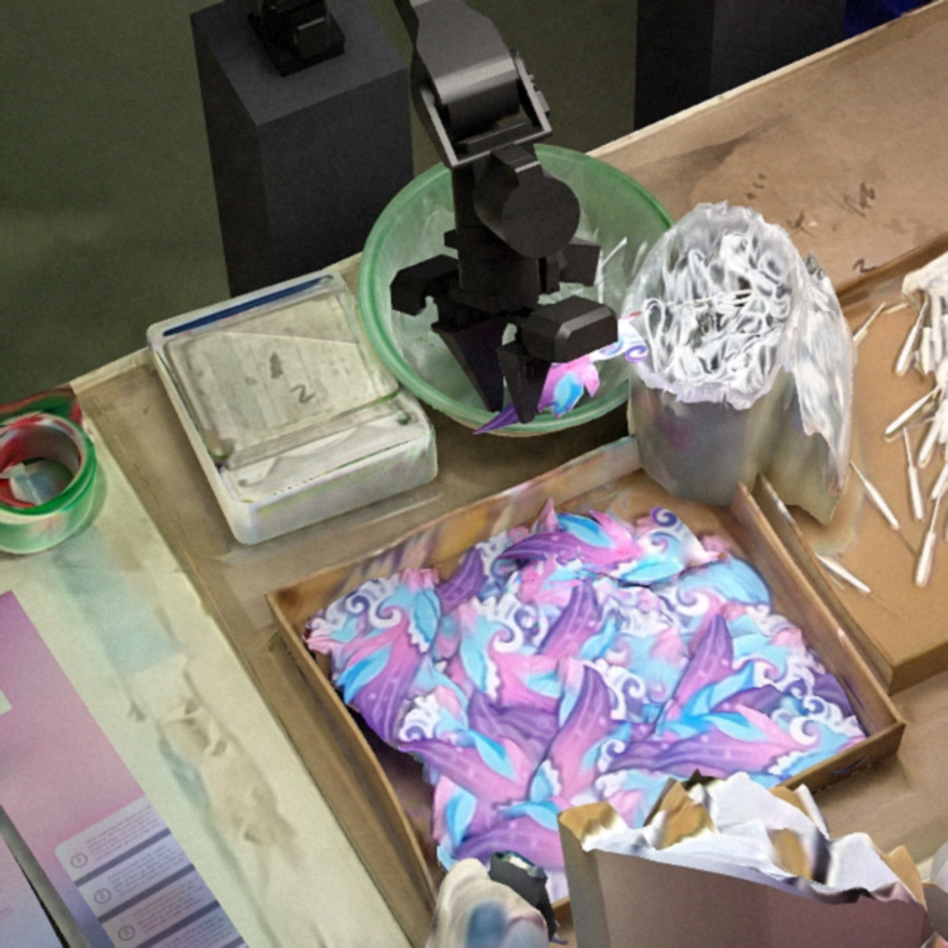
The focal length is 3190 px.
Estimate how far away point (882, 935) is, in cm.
203.0
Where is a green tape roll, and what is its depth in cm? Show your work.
Location: (21, 439)
Opposite edges: (48, 389), (48, 548)
Size in the image = 548 - 389 = 159 px
True size: about 12.9 cm
Distance from the camera = focal length * true size / size in the image = 3190 * 12.9 / 159 = 258.8 cm
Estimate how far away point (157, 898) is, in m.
2.285
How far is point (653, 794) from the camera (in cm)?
241.2
